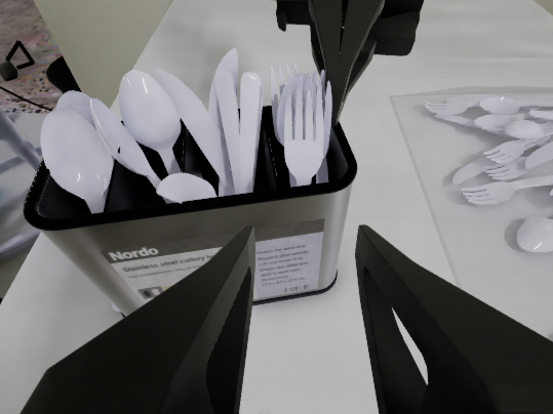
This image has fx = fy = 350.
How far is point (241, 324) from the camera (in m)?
0.10
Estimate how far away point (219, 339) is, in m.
0.10
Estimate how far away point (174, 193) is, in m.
0.17
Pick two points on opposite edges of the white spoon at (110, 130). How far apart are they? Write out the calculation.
Real size ≈ 5.0 cm
Endpoints: (90, 103), (145, 176)
Size in pixels = √((145 − 90)² + (176 − 103)²) = 91 px
